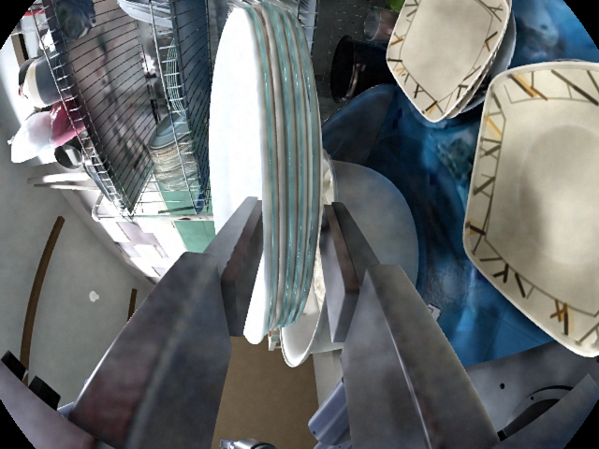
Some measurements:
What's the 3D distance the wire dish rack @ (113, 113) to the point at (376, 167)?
Roughly 0.736 meters in a straight line.
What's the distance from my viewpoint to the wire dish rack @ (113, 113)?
Estimated at 0.484 meters.
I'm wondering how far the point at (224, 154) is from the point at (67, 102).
It comes to 0.538 meters.
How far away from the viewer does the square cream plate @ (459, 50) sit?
It's roughly 0.203 meters from the lens.
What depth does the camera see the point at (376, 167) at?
I'd say 0.531 meters.
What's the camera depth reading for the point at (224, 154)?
About 0.230 meters from the camera.
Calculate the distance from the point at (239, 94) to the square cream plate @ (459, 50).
The distance is about 0.288 meters.
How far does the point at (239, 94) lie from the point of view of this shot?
Looks like 0.160 meters.
